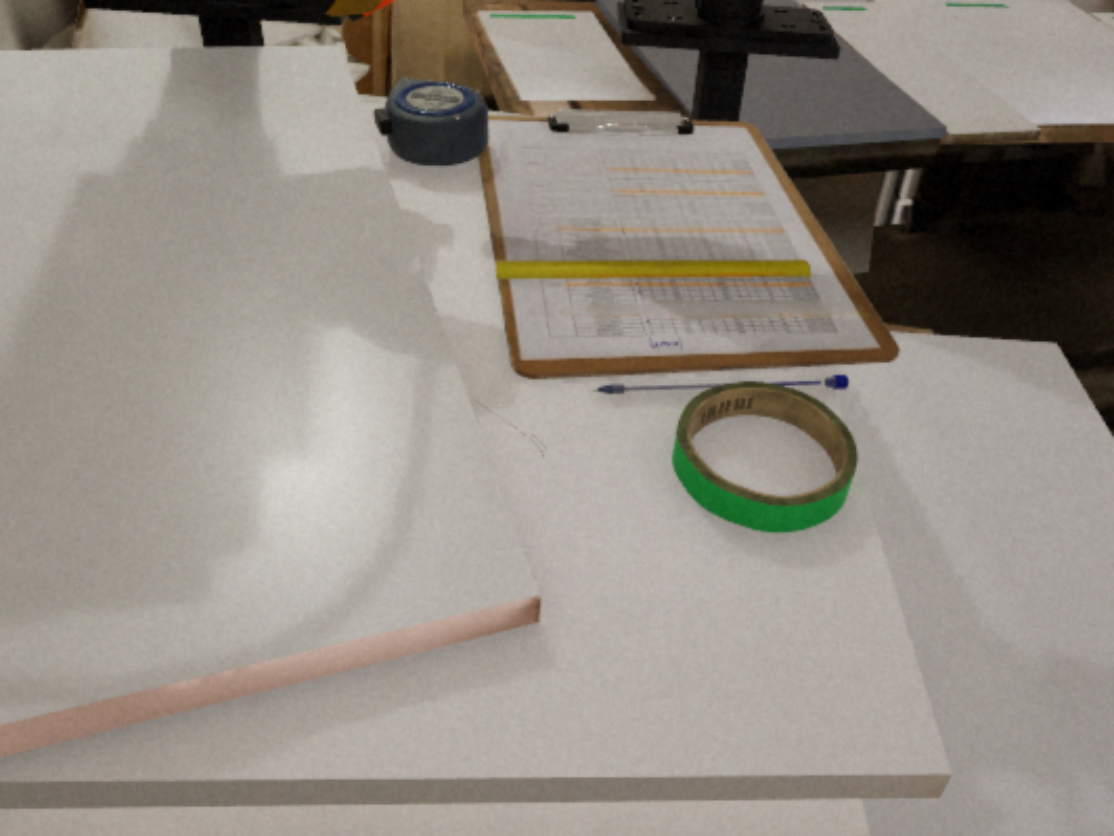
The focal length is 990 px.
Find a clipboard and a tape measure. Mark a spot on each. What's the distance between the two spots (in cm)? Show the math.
Clipboard: pixel (717, 187), depth ≈ 72.4 cm
Tape measure: pixel (440, 116), depth ≈ 67.5 cm
Difference across the image ≈ 19.4 cm
Depth difference = 72.4 - 67.5 = 4.9 cm
Total distance = √(difference across the image² + depth difference²) = √(19.4² + 4.9²) = 20.0 cm
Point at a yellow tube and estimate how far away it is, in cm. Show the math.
Location: (746, 269)
Edges: (496, 269), (810, 269)
Span in the image = 810 - 496 = 314 px
True span ≈ 19.9 cm
Depth = focal length × true span / span in the image = 990 × 19.9 / 314 = 62.7 cm
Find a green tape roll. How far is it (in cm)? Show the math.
Location: (788, 514)
Edges: (676, 426), (850, 484)
Span in the image = √((850 - 676)² + (484 - 426)²) = 183 px
True span ≈ 8.8 cm
Depth = focal length × true span / span in the image = 990 × 8.8 / 183 = 47.6 cm
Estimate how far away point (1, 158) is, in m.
0.596
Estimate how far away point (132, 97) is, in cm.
68.1
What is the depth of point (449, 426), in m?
0.464
